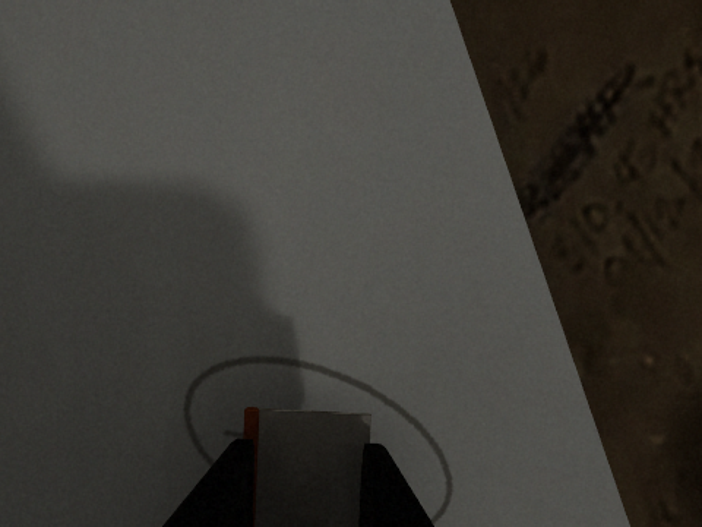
**Question:** How far from the camera would you say pixel (183,155) is? Measure in centimeters. Digits only.
**Answer:** 13.2

**Question:** I need to know: is pixel (62,346) over 20 centimeters from the camera? (yes/no)
**Answer:** no

**Question:** Find the distance between pixel (37,507) and the camera. Measure in centimeters. Digits only.
**Answer:** 13.8

**Question:** Can you tell if pixel (139,46) is closer to the camera than pixel (242,502)? (yes/no)
**Answer:** no

**Question:** Does pixel (449,388) lie beyond 8.4 centimeters of the camera? (yes/no)
**Answer:** yes

**Question:** What's the range from the camera to pixel (518,251)? Measure in centimeters. Digits only.
**Answer:** 13.7

